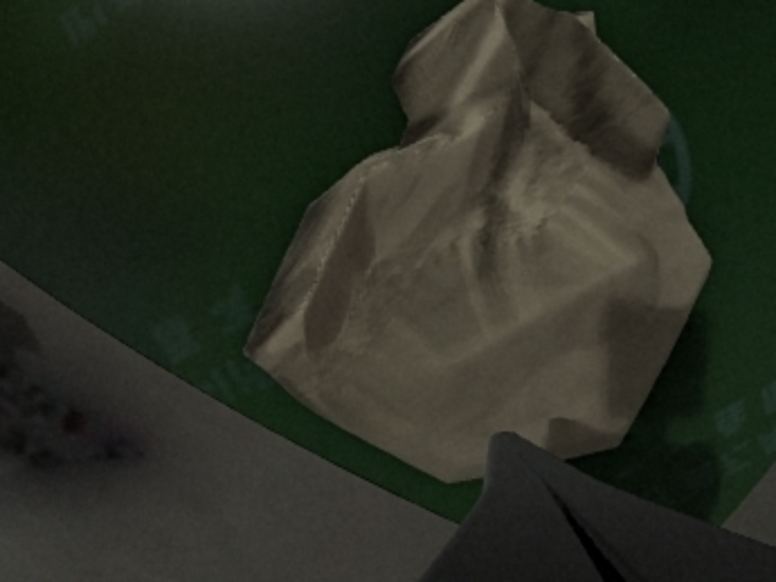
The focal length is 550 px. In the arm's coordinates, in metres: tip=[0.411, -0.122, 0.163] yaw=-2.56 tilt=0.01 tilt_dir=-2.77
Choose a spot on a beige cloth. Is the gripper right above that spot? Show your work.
Beige cloth: pixel (574, 275)
Where the gripper would land: (455, 288)
Offset right in the picture ≈ 0.040 m
Offset up in the picture ≈ 0.008 m
Picture right, in the arm's axes = (cos(yaw), sin(yaw)) = (cos(-2.56), sin(-2.56)) = (-0.836, -0.549)
Picture up, in the arm's axes = (-sin(yaw), cos(yaw)) = (0.549, -0.836)
Move = offset right * picture right + offset up * picture up = 0.040 * (-0.836, -0.549) + 0.008 * (0.549, -0.836) = (-0.029, -0.029) m
New position = tip + move = (0.411, -0.122) + (-0.029, -0.029) = (0.382, -0.151) m
Distance to move = sqrt((-0.029)^2 + (-0.029)^2) = 0.041 m
Lined up (within 0.02 m)? 0.041 >= 0.02, so no
